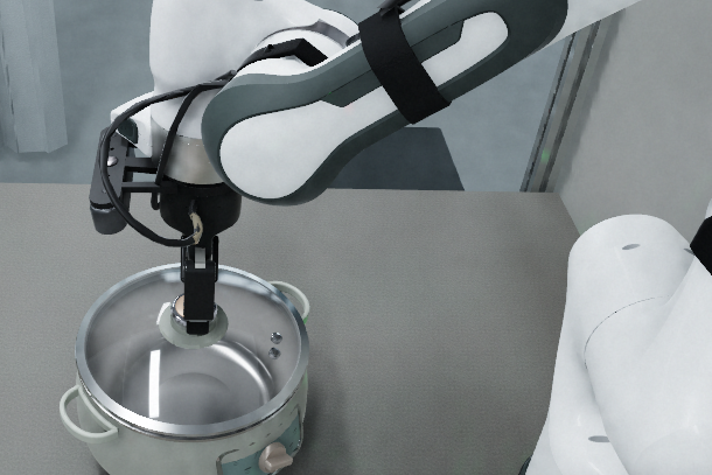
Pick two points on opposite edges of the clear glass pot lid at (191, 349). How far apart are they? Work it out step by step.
Real span ~ 24.4 cm
Edges: (74, 349), (309, 349)
Span in the image = 309 - 74 = 235 px
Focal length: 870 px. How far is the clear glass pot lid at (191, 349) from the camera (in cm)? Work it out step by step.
Depth = focal length * real span / span in the image = 870 * 24.4 / 235 = 90.3 cm
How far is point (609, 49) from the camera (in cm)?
126.0
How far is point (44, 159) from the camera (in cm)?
266.6
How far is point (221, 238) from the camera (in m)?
1.274
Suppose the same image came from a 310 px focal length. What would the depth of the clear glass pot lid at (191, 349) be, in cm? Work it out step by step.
Depth = focal length * real span / span in the image = 310 * 24.4 / 235 = 32.2 cm
